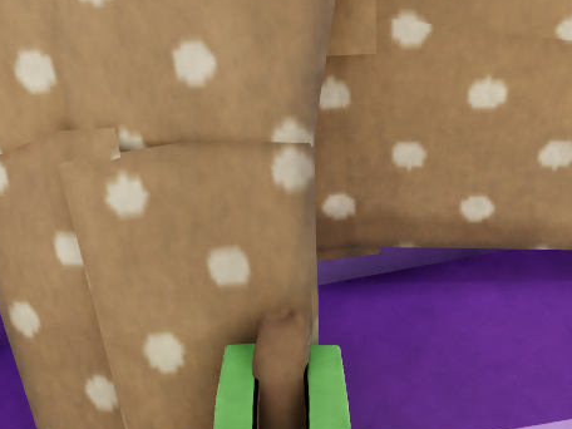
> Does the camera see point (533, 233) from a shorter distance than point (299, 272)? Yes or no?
no
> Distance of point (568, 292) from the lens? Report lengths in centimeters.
21.5
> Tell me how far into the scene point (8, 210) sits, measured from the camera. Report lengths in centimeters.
16.3
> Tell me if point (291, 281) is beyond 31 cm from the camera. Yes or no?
no
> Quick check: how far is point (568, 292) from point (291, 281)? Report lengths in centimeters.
10.3
